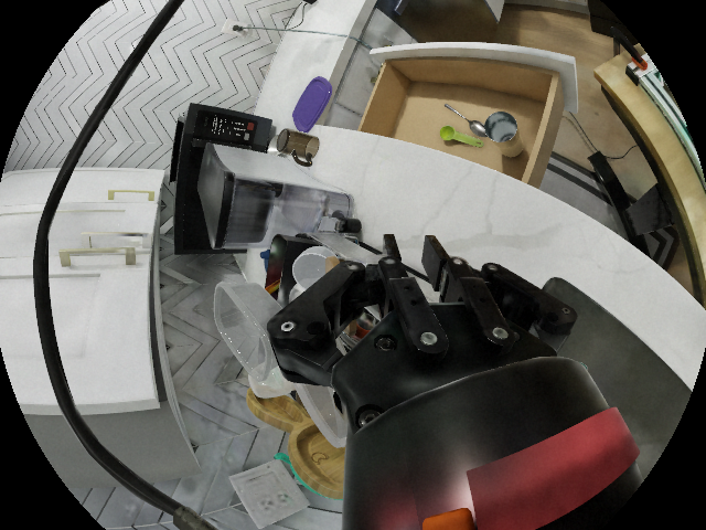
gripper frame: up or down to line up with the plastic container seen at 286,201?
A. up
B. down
B
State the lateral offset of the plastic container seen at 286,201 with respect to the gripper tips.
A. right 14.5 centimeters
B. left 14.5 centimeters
B
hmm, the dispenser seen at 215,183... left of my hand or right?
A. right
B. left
B
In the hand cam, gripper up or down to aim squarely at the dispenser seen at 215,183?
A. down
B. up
B
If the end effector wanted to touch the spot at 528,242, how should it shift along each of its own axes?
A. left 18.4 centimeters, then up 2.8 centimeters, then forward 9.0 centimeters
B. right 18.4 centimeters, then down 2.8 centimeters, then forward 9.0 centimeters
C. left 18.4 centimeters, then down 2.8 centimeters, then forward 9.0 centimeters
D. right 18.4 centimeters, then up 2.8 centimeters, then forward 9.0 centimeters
B
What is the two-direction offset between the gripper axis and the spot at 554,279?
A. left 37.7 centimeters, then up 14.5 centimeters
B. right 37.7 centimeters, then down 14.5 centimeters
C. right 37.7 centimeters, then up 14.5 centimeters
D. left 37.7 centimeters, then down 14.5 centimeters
B
